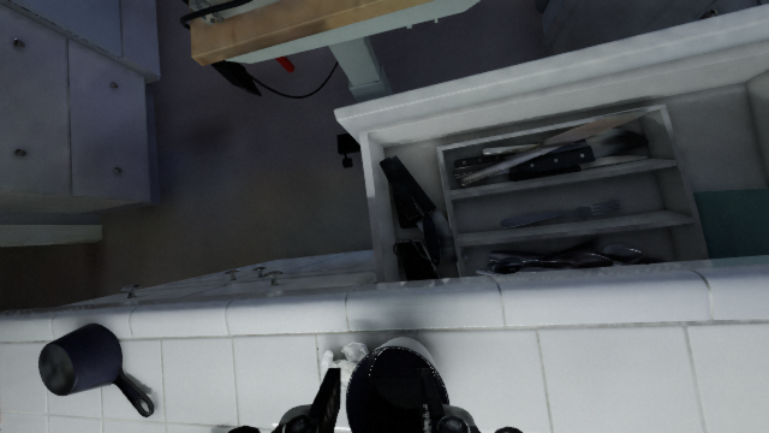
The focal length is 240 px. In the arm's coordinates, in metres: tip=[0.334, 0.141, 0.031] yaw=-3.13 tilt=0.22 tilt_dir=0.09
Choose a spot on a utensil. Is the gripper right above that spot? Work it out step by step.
Utensil: pixel (443, 236)
Where the gripper would land: (405, 314)
Offset right in the picture ≈ 0.042 m
Offset up in the picture ≈ 0.073 m
Picture right, in the arm's axes = (cos(yaw), sin(yaw)) = (cos(-3.13), sin(-3.13)) = (-1.000, -0.012)
Picture up, in the arm's axes = (-sin(yaw), cos(yaw)) = (0.012, -1.000)
Move = offset right × picture right + offset up × picture up = 0.042 × (-1.000, -0.012) + 0.073 × (0.012, -1.000) = (-0.041, -0.074) m
Goal = tip + move = (0.334, 0.141) + (-0.041, -0.074) = (0.293, 0.067) m
Distance to move = √((-0.041)² + (-0.074)²) = 0.085 m
Lined up (within 0.02 m)? 0.085 ≥ 0.02, so no
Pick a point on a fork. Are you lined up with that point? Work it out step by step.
Fork: pixel (525, 220)
Where the gripper would land: (405, 314)
Offset right in the picture ≈ 0.168 m
Offset up in the picture ≈ 0.098 m
Picture right, in the arm's axes = (cos(yaw), sin(yaw)) = (cos(-3.13), sin(-3.13)) = (-1.000, -0.012)
Picture up, in the arm's axes = (-sin(yaw), cos(yaw)) = (0.012, -1.000)
Move = offset right × picture right + offset up × picture up = 0.168 × (-1.000, -0.012) + 0.098 × (0.012, -1.000) = (-0.167, -0.100) m
Goal = tip + move = (0.334, 0.141) + (-0.167, -0.100) = (0.167, 0.041) m
Distance to move = √((-0.167)² + (-0.100)²) = 0.195 m
Lined up (within 0.02 m)? 0.195 ≥ 0.02, so no
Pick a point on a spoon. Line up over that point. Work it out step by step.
Spoon: pixel (583, 261)
Where the gripper would land: (405, 314)
Offset right in the picture ≈ 0.241 m
Offset up in the picture ≈ 0.037 m
Picture right, in the arm's axes = (cos(yaw), sin(yaw)) = (cos(-3.13), sin(-3.13)) = (-1.000, -0.012)
Picture up, in the arm's axes = (-sin(yaw), cos(yaw)) = (0.012, -1.000)
Move = offset right × picture right + offset up × picture up = 0.241 × (-1.000, -0.012) + 0.037 × (0.012, -1.000) = (-0.241, -0.040) m
Goal = tip + move = (0.334, 0.141) + (-0.241, -0.040) = (0.093, 0.101) m
Distance to move = √((-0.241)² + (-0.040)²) = 0.244 m
Already lined up (within 0.02 m)? 0.244 ≥ 0.02, so no
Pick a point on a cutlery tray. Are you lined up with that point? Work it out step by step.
Cutlery tray: pixel (673, 220)
Where the gripper would land: (405, 314)
Offset right in the picture ≈ 0.333 m
Offset up in the picture ≈ 0.097 m
Picture right, in the arm's axes = (cos(yaw), sin(yaw)) = (cos(-3.13), sin(-3.13)) = (-1.000, -0.012)
Picture up, in the arm's axes = (-sin(yaw), cos(yaw)) = (0.012, -1.000)
Move = offset right × picture right + offset up × picture up = 0.333 × (-1.000, -0.012) + 0.097 × (0.012, -1.000) = (-0.332, -0.101) m
Goal = tip + move = (0.334, 0.141) + (-0.332, -0.101) = (0.002, 0.040) m
Distance to move = √((-0.332)² + (-0.101)²) = 0.347 m
Lined up (within 0.02 m)? 0.347 ≥ 0.02, so no
